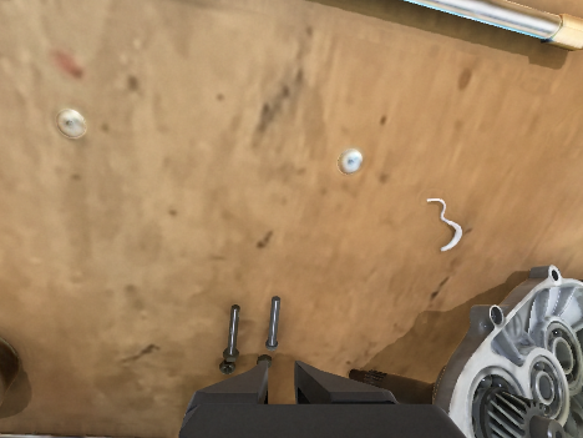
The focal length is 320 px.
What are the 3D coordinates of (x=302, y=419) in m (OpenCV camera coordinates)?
(0.002, 0.051, 0.082)

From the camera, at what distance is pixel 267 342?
21.9 cm

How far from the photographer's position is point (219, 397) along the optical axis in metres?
0.086

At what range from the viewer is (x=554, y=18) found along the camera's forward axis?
0.524ft

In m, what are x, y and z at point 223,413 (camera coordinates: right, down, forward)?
(-0.018, 0.051, 0.081)

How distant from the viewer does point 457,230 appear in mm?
209

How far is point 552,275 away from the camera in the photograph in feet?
0.721

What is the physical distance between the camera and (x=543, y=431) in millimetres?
141

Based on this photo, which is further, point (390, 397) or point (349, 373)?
point (349, 373)

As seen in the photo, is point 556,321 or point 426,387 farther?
point 556,321

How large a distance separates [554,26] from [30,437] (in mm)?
401

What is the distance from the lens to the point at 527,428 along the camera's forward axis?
145 mm

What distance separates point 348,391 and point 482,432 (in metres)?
0.104

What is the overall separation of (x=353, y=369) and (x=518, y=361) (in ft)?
0.351

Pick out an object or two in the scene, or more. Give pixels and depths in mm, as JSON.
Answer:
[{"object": "dark grey bolt", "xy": [229, 353], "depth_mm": 212}, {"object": "long metal rod", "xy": [512, 13], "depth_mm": 154}]

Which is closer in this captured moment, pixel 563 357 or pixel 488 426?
pixel 488 426

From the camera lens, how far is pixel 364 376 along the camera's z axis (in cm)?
23.3
